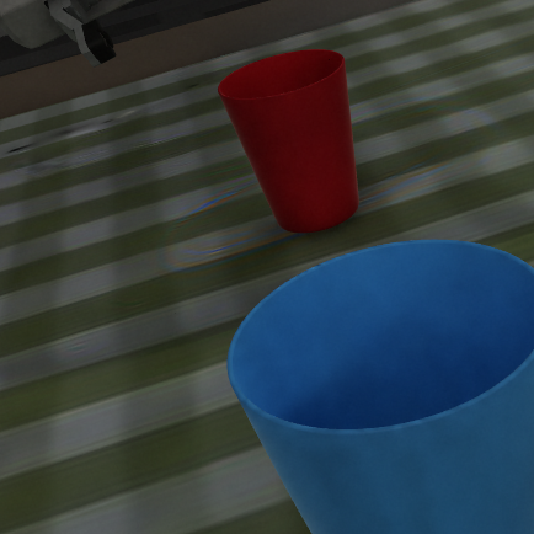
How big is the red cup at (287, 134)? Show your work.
Physical span: about 9.7 cm
Opposite edges: (279, 54), (298, 232)
Span in pixels = sqrt((298 - 279)^2 + (232 - 54)^2) = 179 px
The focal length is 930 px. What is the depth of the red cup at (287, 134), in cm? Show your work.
Depth = focal length * physical span / span in pixels = 930 * 9.7 / 179 = 50.4 cm
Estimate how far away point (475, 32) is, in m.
0.73
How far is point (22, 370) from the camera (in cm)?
44.5
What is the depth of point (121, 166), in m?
0.65
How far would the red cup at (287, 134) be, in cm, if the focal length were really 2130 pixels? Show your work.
Depth = focal length * physical span / span in pixels = 2130 * 9.7 / 179 = 115.4 cm
